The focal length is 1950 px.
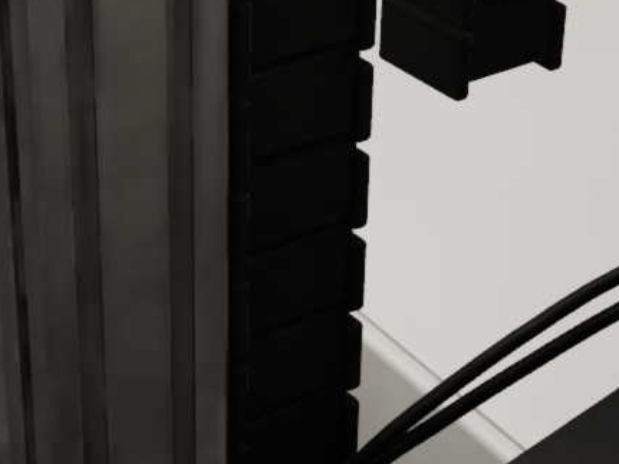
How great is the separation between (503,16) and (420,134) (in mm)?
794

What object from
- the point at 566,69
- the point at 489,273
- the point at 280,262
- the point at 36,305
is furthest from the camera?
the point at 566,69

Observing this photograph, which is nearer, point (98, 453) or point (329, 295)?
point (98, 453)

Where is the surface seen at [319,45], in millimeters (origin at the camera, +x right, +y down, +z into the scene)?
(3, -50, 524)

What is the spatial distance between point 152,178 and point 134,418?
0.05 meters

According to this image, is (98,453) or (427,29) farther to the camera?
(427,29)

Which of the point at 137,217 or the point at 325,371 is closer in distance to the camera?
the point at 137,217

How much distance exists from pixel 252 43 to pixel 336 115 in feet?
0.13

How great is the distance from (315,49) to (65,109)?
199 mm

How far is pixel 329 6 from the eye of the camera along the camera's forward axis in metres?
0.52

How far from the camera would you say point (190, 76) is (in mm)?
356

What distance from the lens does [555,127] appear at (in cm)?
144.6

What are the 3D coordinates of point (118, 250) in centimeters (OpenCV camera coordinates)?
(-3.5, 0.3, 35.8)

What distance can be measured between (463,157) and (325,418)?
2.701 ft

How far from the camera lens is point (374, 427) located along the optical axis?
3.941 feet

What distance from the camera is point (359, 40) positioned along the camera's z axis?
0.53m

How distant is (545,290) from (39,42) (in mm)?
928

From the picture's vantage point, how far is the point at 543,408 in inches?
43.89

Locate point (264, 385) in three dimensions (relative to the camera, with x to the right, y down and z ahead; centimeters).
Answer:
(-1.3, 4.5, 56.7)

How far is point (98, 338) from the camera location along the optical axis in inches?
14.55

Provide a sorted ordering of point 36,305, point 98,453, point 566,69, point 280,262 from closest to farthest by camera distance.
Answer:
point 36,305
point 98,453
point 280,262
point 566,69

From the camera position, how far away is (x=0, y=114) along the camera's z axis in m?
0.34

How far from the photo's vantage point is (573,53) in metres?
1.57
